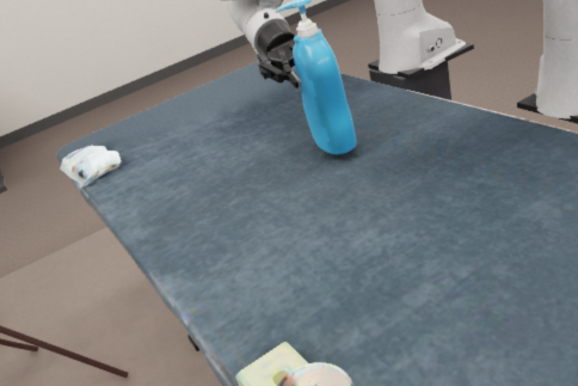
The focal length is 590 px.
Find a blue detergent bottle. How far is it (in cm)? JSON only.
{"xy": [317, 73], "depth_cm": 107.9}
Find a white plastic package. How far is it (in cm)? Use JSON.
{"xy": [90, 163], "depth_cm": 145.8}
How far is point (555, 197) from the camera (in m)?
0.901
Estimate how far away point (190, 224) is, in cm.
114.1
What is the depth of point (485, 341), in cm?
70.9
